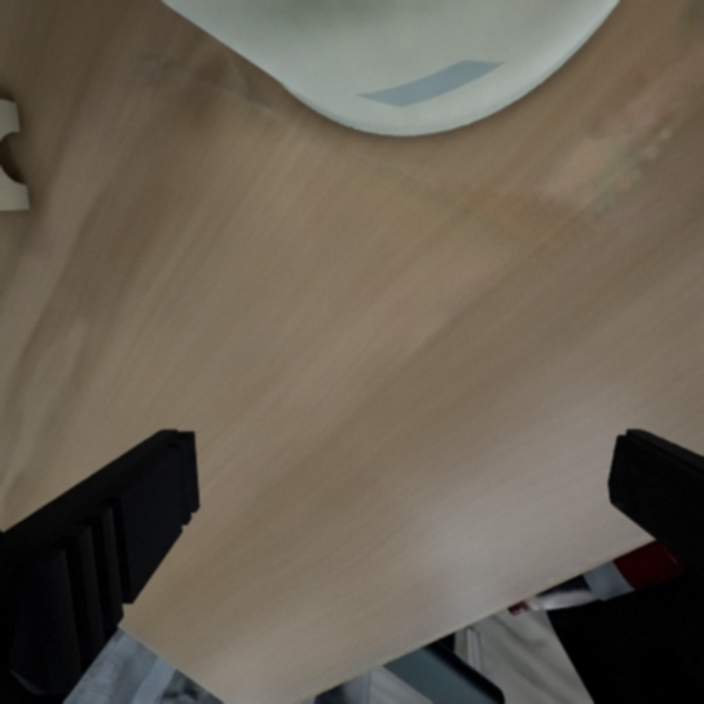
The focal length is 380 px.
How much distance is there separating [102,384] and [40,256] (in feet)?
0.32

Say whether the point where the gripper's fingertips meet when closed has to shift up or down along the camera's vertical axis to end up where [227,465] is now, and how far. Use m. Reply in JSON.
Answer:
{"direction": "down", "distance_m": 0.066}

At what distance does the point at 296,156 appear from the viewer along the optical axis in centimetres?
20.3

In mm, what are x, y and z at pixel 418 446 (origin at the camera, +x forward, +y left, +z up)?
(257, -45, -63)

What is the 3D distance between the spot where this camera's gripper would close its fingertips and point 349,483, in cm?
21.8

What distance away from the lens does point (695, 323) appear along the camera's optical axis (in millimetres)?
194

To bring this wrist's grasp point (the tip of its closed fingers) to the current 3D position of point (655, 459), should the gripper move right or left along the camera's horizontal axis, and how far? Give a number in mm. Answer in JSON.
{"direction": "right", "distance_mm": 42}

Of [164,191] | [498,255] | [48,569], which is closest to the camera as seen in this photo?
[48,569]

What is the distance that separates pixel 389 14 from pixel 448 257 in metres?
0.15

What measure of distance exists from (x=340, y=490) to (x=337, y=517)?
0.03 metres

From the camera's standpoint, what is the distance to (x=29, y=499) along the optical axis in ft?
1.23

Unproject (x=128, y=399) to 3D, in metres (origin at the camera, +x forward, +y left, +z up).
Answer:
(0.296, 0.173, -0.037)

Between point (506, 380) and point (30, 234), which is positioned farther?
point (30, 234)

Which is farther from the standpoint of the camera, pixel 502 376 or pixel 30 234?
pixel 30 234

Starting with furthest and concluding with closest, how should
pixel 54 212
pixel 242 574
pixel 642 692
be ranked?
pixel 642 692
pixel 242 574
pixel 54 212

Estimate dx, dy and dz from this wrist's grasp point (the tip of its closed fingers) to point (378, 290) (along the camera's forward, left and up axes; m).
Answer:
(0.145, -0.006, 0.059)

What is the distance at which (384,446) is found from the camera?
0.26 m

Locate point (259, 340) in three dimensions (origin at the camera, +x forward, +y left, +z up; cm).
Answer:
(25.1, 6.1, 0.8)

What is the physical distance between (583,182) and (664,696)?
65.4cm

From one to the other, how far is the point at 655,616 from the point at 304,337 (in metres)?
0.67

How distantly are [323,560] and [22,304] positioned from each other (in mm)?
305

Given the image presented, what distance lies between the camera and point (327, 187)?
0.675 ft

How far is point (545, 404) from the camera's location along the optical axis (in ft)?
0.74

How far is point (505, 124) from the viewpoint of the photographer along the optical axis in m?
0.18

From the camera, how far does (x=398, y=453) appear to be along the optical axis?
0.26 meters

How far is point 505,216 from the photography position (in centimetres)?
19.3

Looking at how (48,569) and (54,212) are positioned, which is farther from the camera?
(54,212)
